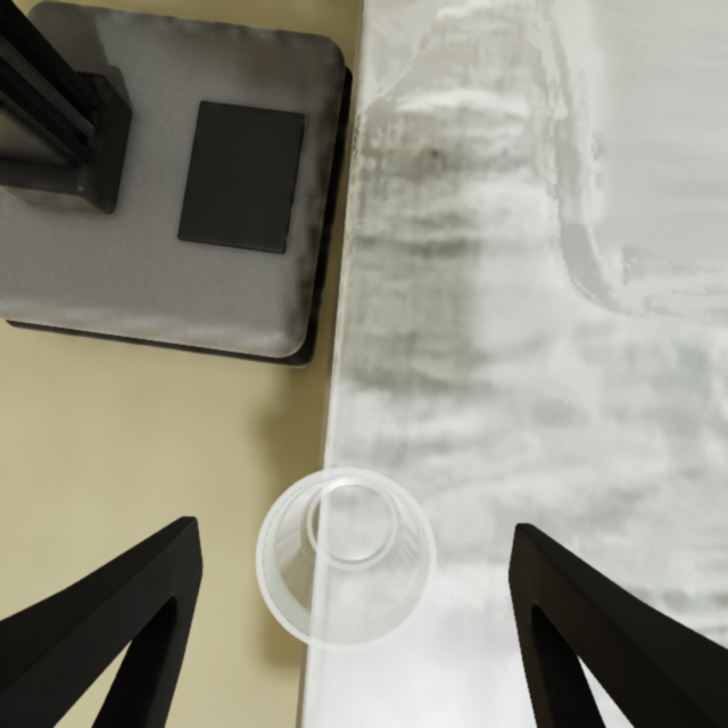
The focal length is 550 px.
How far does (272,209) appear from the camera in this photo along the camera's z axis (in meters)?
0.75

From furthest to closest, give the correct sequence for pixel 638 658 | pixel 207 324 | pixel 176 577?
pixel 207 324
pixel 176 577
pixel 638 658

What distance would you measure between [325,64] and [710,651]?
855 mm

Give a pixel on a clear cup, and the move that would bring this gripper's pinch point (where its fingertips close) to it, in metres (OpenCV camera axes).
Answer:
(363, 590), offset (0.001, 0.034, 0.061)

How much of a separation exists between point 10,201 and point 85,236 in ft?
0.39

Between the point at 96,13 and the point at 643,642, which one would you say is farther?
the point at 96,13

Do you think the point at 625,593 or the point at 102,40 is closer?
the point at 625,593

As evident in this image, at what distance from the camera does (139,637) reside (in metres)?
0.09

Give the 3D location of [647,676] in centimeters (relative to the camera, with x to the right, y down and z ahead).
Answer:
(3.1, 3.4, 6.0)

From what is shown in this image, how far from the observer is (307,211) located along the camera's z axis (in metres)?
0.77

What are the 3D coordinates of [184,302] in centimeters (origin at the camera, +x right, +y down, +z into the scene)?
(-24.4, -8.5, 75.4)

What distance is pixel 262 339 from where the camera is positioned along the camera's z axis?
0.76 metres

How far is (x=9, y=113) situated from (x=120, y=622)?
0.65 metres

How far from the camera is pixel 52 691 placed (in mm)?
61

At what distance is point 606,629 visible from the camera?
69 mm

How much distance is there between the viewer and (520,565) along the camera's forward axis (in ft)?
0.34

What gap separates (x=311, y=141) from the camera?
771 mm

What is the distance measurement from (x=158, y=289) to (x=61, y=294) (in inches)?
5.24
